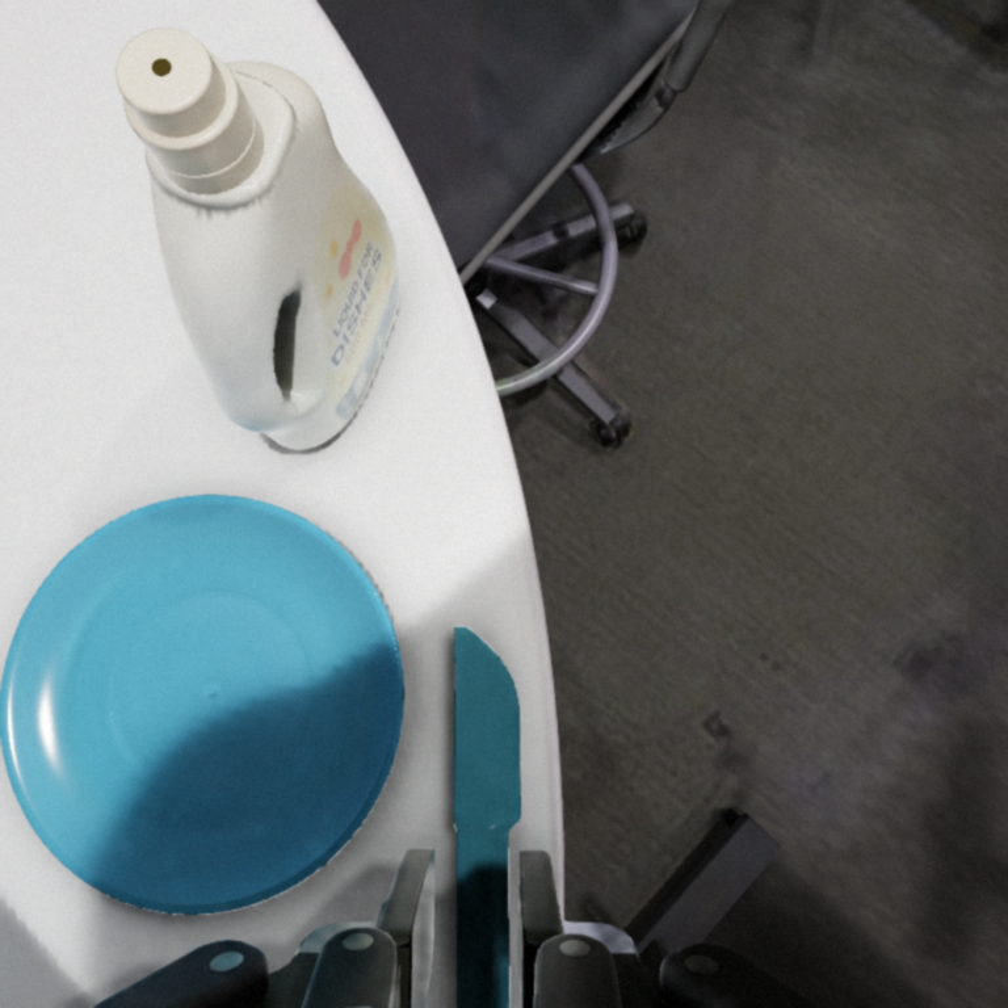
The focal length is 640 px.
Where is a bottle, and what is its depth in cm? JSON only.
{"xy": [252, 138], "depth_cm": 9.6}
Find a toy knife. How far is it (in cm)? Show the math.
Pixel: (487, 856)
Edges: (454, 817), (521, 817)
Size in the image = 521 - 454 = 67 px
True size ≈ 1.7 cm
Distance = focal length * true size / size in the image = 640 * 1.7 / 67 = 16.2 cm
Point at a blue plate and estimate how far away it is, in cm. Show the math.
Pixel: (177, 628)
Edges: (202, 495), (202, 914)
Size in the image = 914 - 495 = 419 px
True size ≈ 10.0 cm
Distance = focal length * true size / size in the image = 640 * 10.0 / 419 = 15.3 cm
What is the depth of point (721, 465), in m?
1.237
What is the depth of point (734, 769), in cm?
116.3
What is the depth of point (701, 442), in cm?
124.3
